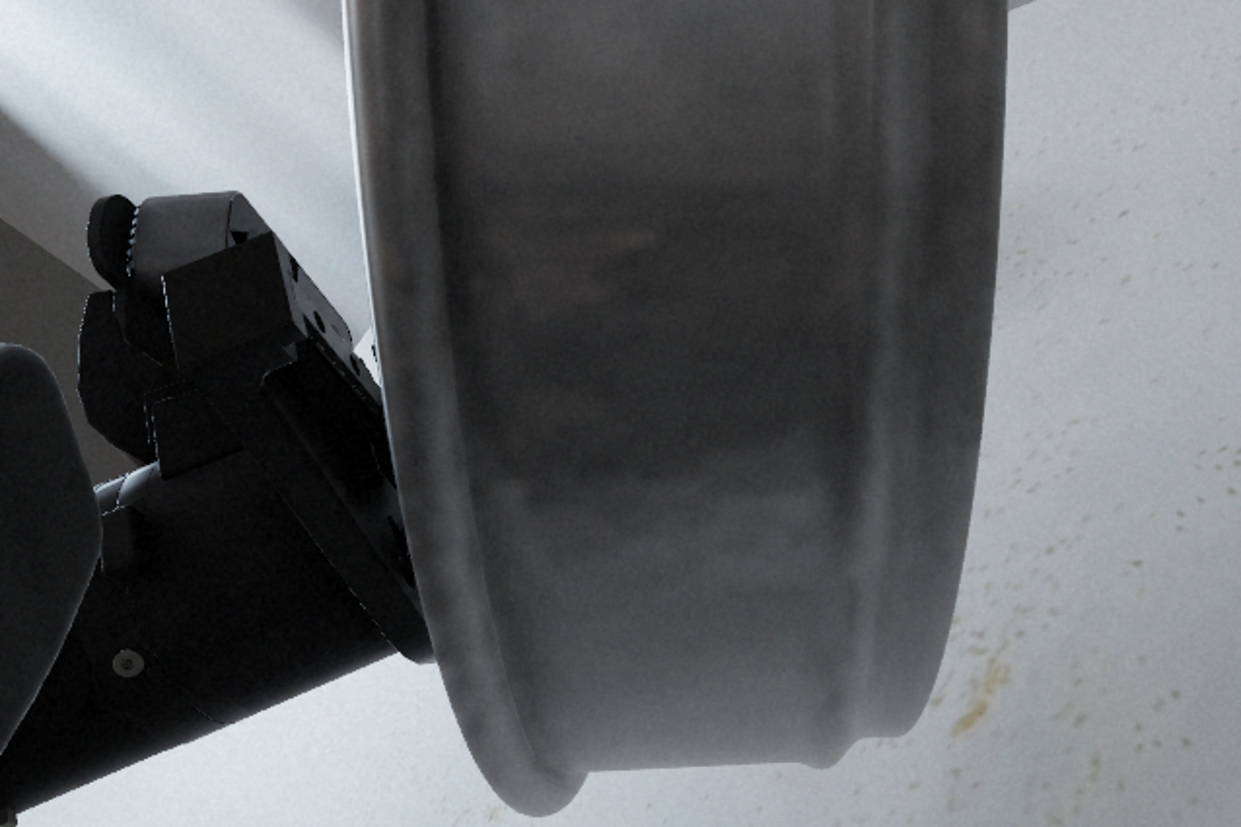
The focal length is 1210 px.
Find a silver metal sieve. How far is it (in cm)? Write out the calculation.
Location: (561, 265)
Edge pixels: (368, 289), (995, 289)
Size in pixels = 995 - 368 = 627 px
Real size ≈ 4.8 cm
Depth = focal length × real size / size in pixels = 1210 × 4.8 / 627 = 9.3 cm
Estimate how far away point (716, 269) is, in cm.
9.2
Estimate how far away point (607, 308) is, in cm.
9.2
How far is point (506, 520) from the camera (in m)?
0.10
